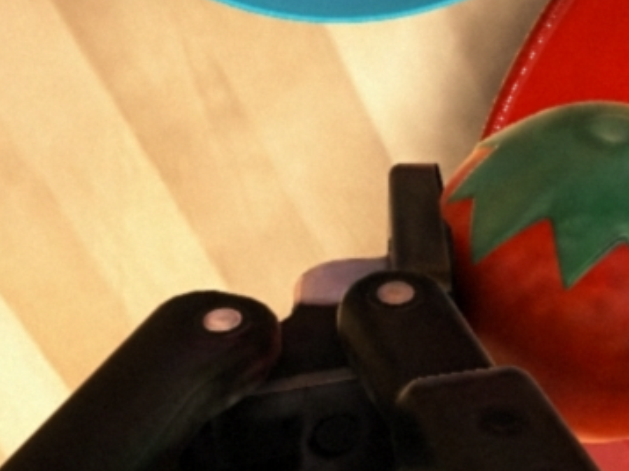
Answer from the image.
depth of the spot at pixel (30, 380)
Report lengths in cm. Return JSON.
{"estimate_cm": 30}

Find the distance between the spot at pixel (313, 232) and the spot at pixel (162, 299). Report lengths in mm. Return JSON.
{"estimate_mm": 43}

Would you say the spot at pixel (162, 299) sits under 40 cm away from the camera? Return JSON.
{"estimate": true}

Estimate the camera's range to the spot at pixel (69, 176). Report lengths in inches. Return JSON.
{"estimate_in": 11}

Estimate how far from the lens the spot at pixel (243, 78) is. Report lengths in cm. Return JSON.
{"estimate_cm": 26}

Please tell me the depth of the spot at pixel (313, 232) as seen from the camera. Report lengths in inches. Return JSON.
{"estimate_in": 11}

